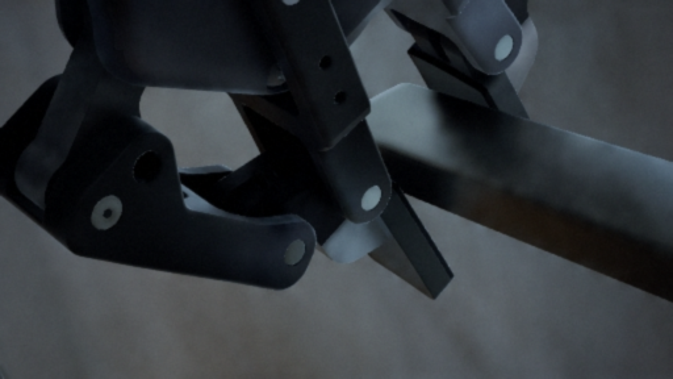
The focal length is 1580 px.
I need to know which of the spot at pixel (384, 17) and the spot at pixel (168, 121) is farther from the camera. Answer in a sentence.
My answer is the spot at pixel (168, 121).

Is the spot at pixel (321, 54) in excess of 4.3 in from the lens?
Yes

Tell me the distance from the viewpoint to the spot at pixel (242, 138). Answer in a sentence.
The depth is 23 in.

